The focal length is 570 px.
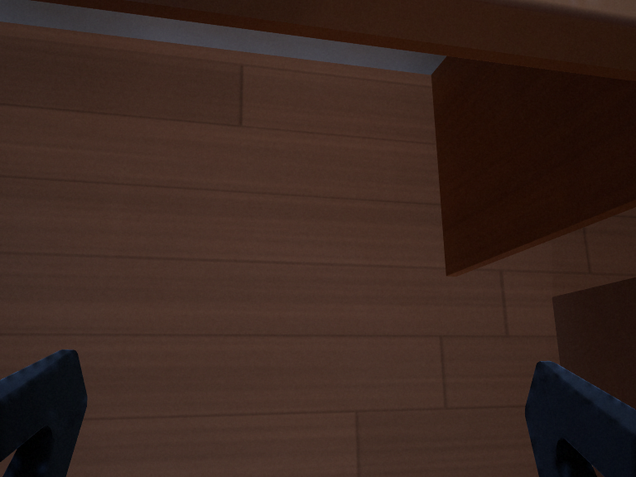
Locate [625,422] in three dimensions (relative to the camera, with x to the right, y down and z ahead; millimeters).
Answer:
(45, 27, 82)

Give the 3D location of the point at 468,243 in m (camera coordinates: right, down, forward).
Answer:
(0.259, 0.008, 0.976)

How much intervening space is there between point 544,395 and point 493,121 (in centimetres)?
87.2

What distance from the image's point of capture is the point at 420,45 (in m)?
0.34

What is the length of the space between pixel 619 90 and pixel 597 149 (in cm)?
7.1

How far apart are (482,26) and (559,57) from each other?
5.5 cm

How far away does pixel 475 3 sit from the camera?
0.25m

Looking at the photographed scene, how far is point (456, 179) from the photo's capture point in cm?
102.7

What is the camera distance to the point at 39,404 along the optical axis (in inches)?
3.75

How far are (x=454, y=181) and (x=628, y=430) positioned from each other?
98.7 centimetres

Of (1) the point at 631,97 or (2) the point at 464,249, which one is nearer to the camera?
(1) the point at 631,97

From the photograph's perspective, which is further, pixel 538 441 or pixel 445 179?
pixel 445 179

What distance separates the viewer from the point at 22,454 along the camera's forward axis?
9.9cm

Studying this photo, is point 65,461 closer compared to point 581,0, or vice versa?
point 65,461

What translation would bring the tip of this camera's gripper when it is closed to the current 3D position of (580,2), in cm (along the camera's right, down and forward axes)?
(12.1, -13.6, 14.4)

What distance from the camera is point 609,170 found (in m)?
0.66

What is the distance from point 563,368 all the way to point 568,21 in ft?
0.70

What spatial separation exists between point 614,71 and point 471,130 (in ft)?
2.04

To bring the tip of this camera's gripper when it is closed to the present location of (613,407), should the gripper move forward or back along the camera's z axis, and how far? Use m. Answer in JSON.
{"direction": "back", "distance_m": 0.026}

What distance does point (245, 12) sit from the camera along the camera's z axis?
0.823 feet

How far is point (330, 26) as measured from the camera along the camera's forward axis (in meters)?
0.26

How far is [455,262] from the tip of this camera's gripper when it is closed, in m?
0.94

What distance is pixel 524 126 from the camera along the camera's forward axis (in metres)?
0.83

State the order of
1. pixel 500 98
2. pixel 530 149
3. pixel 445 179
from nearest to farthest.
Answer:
pixel 530 149, pixel 500 98, pixel 445 179

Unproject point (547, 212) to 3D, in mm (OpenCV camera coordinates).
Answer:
(312, -35, 769)

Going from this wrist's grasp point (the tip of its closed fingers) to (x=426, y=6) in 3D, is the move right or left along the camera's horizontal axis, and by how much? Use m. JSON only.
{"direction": "right", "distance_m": 0.050}

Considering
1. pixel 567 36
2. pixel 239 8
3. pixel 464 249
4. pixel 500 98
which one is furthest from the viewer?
pixel 464 249
